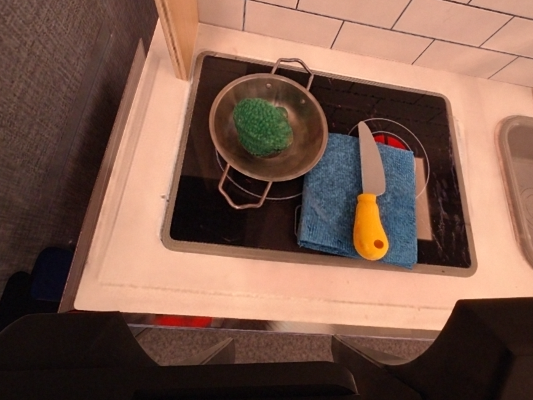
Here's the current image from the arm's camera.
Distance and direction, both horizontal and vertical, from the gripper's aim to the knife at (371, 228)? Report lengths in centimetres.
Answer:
Aiming the tool tip at the knife at (371, 228) without moving forward requires 7 centimetres right and 3 centimetres up.
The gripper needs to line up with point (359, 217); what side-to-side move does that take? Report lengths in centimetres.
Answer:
To line the gripper up with point (359, 217), it needs to move 6 centimetres right.
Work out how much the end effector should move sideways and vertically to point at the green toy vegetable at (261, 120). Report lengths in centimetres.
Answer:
The horizontal and vertical correction to target the green toy vegetable at (261, 120) is 1 centimetre left and 11 centimetres up.
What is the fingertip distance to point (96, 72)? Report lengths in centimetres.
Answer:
Point (96, 72) sits 35 centimetres from the gripper's fingertips.
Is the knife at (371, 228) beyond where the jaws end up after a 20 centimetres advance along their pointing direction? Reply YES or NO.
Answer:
NO
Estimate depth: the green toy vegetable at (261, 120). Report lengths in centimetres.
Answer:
The green toy vegetable at (261, 120) has a depth from the camera of 19 centimetres.
